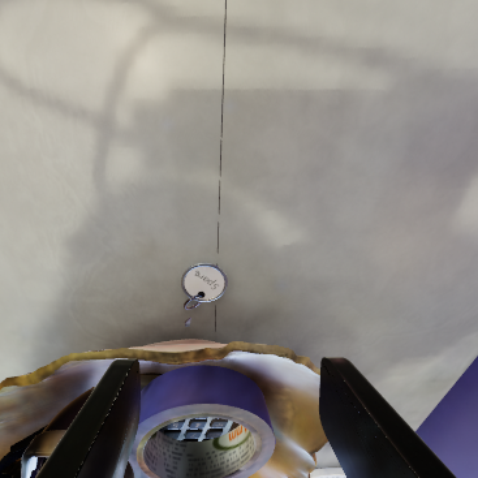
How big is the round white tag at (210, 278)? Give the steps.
Physical size ≈ 3.1 cm
Edges: (183, 290), (225, 273)
Apparent size = √((225 − 183)² + (290 − 273)²) = 45 px
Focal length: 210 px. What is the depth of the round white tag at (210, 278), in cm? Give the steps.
Depth = focal length × physical size / apparent size = 210 × 3.1 / 45 = 14.5 cm
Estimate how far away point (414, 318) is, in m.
0.155
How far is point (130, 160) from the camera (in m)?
0.106
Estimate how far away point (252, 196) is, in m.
0.115
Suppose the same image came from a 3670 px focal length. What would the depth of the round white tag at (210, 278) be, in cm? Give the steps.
Depth = focal length × physical size / apparent size = 3670 × 3.1 / 45 = 252.8 cm
